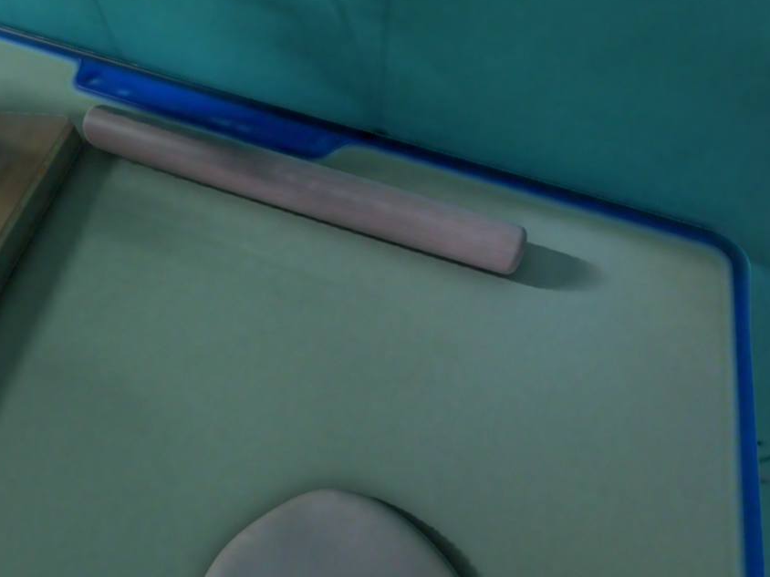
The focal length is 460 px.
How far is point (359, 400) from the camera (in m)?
0.195
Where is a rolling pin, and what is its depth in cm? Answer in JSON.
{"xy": [425, 218], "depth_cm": 21.7}
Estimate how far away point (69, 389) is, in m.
0.194
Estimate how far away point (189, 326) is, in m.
0.211
